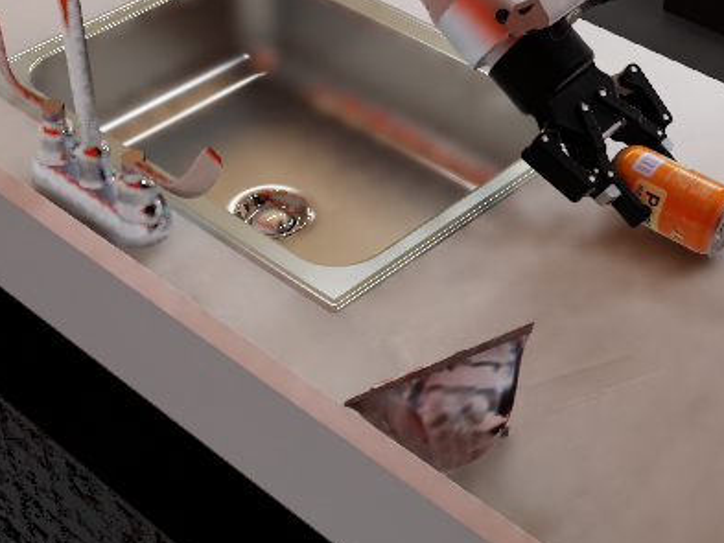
For this image, determine the depth of the orange can seen at (658, 177).
a: 3.6 feet
b: 2.5 feet
c: 1.7 feet
d: 1.1 feet
=> a: 3.6 feet
Compare the depth of point (30, 26) and point (653, 457); which is closer to the camera?
a: point (653, 457)
b: point (30, 26)
=> a: point (653, 457)
Please report the distance between the lens and point (255, 122).
a: 4.8 feet
b: 2.3 feet
c: 10.1 feet
d: 21.3 feet
=> a: 4.8 feet
Can you tell how far point (255, 98) is from the camera?
a: 2.6 feet
b: 0.8 feet
c: 4.9 feet
d: 1.4 feet
=> c: 4.9 feet
Where along the depth axis is point (430, 48), counting from the camera?
a: 8.9 feet
b: 4.5 feet
=> b: 4.5 feet
